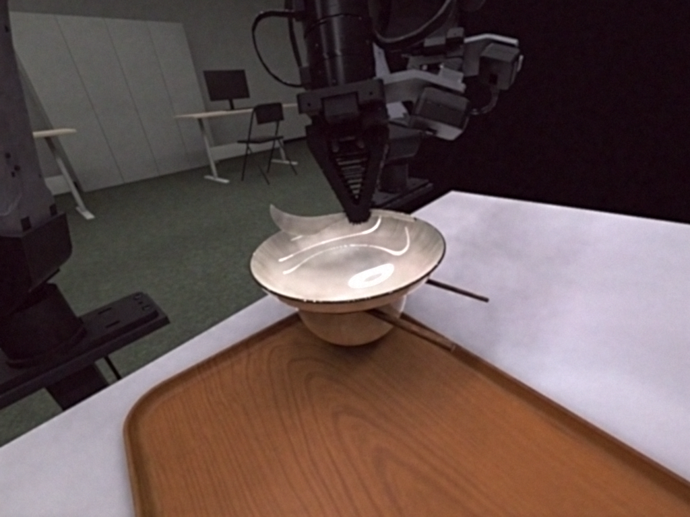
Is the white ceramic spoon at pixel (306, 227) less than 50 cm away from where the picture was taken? Yep.
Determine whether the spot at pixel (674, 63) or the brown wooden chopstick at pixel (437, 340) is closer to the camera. brown wooden chopstick at pixel (437, 340)
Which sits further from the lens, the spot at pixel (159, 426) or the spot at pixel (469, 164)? spot at pixel (469, 164)
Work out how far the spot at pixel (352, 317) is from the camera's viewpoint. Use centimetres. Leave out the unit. 26.3
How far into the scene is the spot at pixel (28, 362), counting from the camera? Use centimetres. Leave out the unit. 30.3
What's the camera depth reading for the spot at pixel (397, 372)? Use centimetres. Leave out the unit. 28.5
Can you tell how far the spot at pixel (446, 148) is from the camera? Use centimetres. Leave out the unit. 151.1
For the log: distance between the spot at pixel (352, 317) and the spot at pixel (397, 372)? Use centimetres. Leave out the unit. 7.2
